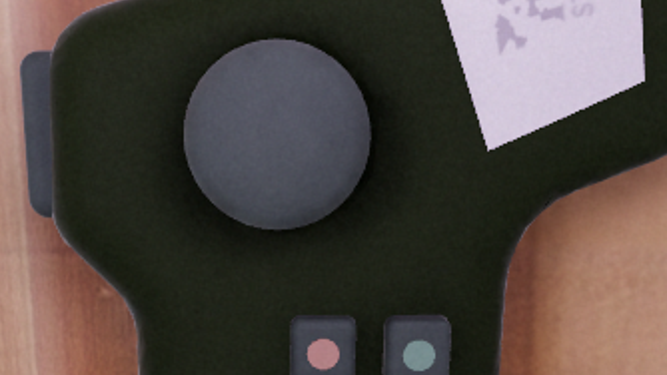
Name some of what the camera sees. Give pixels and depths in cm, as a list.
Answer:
- black game controller [332,232]: 8.6 cm

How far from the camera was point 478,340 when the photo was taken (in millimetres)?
92

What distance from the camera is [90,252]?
88 mm

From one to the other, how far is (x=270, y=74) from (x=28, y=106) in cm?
4.0

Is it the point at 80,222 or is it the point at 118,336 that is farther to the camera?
the point at 118,336

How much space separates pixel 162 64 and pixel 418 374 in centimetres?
5.3

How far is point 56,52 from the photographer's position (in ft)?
0.285

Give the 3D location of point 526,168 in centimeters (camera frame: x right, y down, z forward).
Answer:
(2.6, -0.2, 9.0)

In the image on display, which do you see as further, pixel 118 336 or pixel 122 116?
pixel 118 336

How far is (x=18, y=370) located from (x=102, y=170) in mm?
67

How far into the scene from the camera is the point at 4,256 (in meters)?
0.123

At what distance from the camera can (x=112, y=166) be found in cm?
8.4

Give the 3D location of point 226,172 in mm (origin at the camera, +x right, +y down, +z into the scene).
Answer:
(-12, -1, 72)

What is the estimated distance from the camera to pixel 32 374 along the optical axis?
12.5cm

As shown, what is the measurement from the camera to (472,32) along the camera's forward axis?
87 millimetres

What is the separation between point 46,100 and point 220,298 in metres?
0.037

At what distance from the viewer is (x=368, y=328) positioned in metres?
0.088
